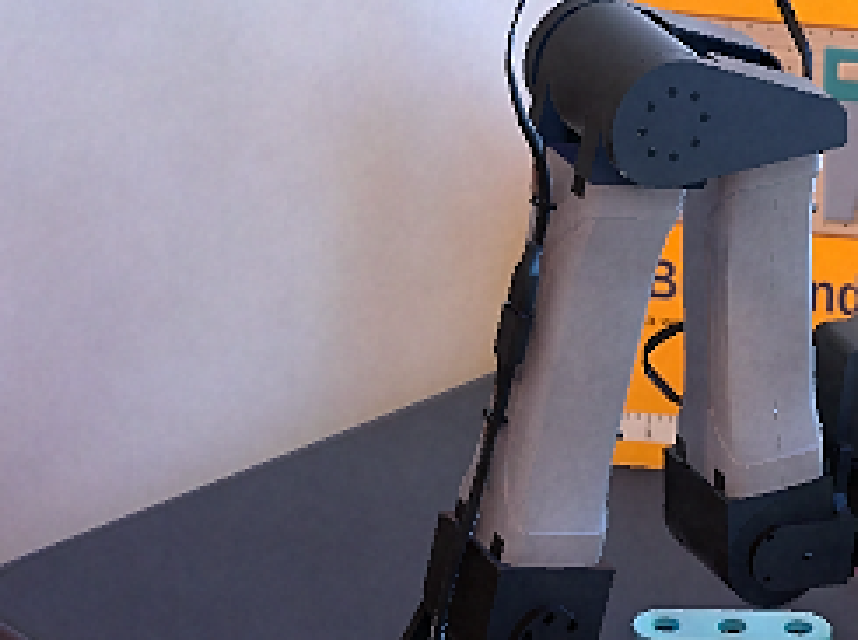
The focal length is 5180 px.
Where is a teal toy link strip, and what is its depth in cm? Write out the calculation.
Position in the image: (768, 638)
Endpoints: (634, 627), (829, 633)
Span in pixels = √((829 − 634)² + (633 − 627)²) = 195 px
Actual span ≈ 10.2 cm
Depth = focal length × actual span / span in pixels = 5180 × 10.2 / 195 = 271.0 cm
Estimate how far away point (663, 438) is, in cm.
287.6
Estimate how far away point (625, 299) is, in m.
2.401
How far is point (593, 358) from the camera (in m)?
2.405
